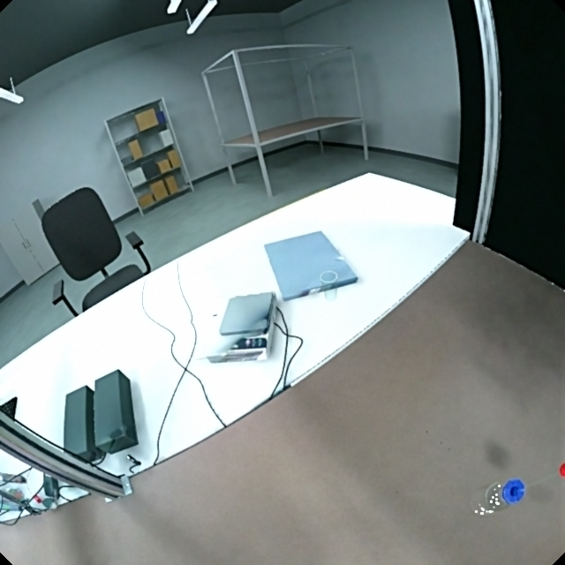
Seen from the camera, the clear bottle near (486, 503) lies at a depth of 210 millimetres.
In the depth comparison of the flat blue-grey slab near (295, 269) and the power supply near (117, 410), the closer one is the power supply.
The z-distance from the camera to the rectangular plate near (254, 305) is 667 millimetres.
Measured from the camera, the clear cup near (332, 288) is 658 millimetres away.
